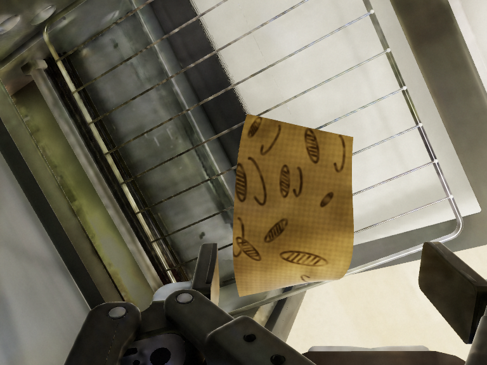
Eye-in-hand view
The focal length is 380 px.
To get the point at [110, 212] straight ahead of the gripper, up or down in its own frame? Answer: down
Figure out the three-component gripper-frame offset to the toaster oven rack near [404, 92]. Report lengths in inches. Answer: right 2.5 in, up 2.6 in, forward 2.9 in
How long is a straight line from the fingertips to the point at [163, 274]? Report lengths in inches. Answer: around 8.1 in
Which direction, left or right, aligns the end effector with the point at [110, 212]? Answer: left
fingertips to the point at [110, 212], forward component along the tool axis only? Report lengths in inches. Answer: around 5.8 in
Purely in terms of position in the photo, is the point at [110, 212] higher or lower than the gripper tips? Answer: higher
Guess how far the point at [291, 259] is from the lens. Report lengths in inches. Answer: around 8.3 in
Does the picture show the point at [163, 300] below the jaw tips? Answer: yes
